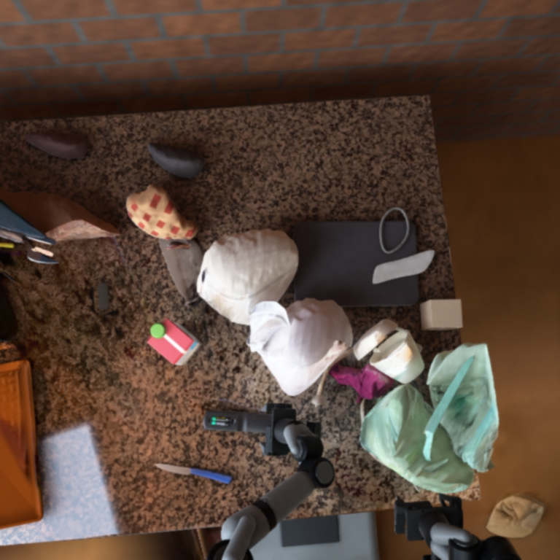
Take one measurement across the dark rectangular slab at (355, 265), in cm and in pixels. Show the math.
Physical size ≈ 23.0 cm
Endpoints: (354, 221), (357, 306)
Apparent size = √((357 - 354)² + (306 - 221)²) = 85 px
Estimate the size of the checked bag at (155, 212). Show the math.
Physical size ≈ 16.3 cm
Endpoints: (136, 191), (179, 239)
Apparent size = √((179 - 136)² + (239 - 191)²) = 64 px
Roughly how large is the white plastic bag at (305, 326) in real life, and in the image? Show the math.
Physical size ≈ 23.4 cm
Endpoints: (263, 360), (336, 302)
Apparent size = √((336 - 263)² + (360 - 302)²) = 93 px
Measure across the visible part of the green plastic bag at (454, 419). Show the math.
Physical size ≈ 30.8 cm
Endpoints: (391, 469), (495, 387)
Apparent size = √((495 - 391)² + (469 - 387)²) = 132 px
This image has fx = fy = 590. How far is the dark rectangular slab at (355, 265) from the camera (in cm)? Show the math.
Depth = focal length × physical size / apparent size = 590 × 23.0 / 85 = 159.6 cm
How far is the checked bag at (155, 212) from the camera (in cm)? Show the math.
Depth = focal length × physical size / apparent size = 590 × 16.3 / 64 = 150.3 cm
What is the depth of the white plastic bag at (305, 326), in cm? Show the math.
Depth = focal length × physical size / apparent size = 590 × 23.4 / 93 = 148.5 cm
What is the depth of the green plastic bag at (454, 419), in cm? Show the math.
Depth = focal length × physical size / apparent size = 590 × 30.8 / 132 = 137.7 cm
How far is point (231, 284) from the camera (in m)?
1.40
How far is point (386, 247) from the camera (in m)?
1.57
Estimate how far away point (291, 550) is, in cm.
201.0
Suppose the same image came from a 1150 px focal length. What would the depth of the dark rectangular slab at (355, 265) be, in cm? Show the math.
Depth = focal length × physical size / apparent size = 1150 × 23.0 / 85 = 311.2 cm
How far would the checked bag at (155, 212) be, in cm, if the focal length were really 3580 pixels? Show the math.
Depth = focal length × physical size / apparent size = 3580 × 16.3 / 64 = 911.8 cm
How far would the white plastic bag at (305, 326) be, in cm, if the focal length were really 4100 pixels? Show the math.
Depth = focal length × physical size / apparent size = 4100 × 23.4 / 93 = 1031.6 cm
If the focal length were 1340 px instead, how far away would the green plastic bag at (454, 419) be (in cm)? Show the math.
Depth = focal length × physical size / apparent size = 1340 × 30.8 / 132 = 312.7 cm
